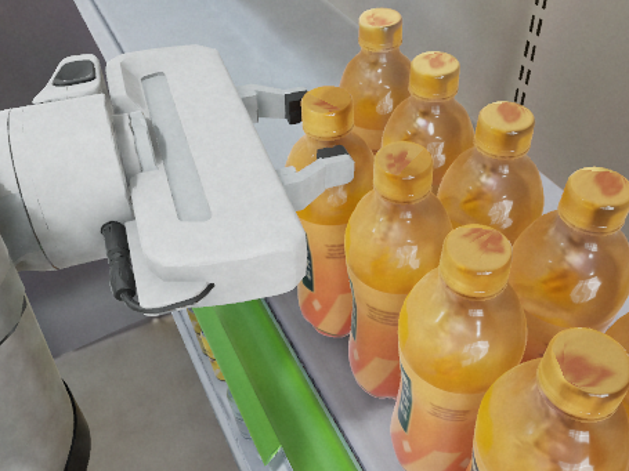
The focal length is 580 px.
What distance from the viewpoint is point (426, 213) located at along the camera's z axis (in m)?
0.31

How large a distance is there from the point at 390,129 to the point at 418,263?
11.3cm

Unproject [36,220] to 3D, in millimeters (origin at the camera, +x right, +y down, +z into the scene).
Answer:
(-132, -7, 280)

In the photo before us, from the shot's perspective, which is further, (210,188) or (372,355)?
(372,355)

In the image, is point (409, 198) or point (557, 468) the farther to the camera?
point (409, 198)

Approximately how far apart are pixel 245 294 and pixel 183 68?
17.2cm

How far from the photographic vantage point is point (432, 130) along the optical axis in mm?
365

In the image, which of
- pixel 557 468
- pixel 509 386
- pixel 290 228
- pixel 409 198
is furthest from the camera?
pixel 409 198

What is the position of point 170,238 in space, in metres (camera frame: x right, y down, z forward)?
(-0.066, 0.001, 0.266)

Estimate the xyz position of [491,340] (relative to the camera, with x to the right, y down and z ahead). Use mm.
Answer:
(81, 48, 262)

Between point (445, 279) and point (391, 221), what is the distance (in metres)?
0.06

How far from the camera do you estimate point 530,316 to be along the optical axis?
313mm

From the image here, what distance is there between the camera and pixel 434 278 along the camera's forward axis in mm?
280

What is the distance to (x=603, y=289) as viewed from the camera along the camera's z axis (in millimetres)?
285

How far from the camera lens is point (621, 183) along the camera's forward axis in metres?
0.27

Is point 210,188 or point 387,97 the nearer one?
point 210,188

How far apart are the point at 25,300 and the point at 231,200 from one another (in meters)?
0.10

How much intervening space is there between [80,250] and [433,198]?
189mm

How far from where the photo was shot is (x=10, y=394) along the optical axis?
0.23m

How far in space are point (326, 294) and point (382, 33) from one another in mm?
187

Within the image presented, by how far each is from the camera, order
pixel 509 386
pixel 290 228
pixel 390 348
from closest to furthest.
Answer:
pixel 509 386
pixel 290 228
pixel 390 348

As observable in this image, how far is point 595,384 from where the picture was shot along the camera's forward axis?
203 millimetres

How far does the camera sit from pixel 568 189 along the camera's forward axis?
27.3cm
